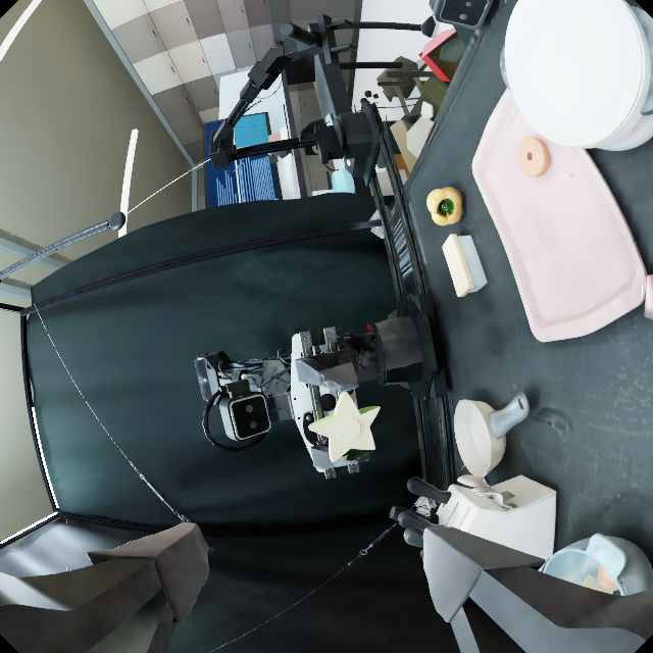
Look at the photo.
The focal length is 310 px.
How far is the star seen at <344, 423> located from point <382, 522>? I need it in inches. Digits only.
26.1
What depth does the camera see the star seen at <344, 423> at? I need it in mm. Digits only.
202
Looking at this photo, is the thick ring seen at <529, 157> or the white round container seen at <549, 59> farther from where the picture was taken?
thick ring
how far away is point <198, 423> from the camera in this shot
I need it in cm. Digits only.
72.8
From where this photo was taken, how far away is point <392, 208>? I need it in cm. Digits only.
69.7
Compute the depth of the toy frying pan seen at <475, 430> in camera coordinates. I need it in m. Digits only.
0.419
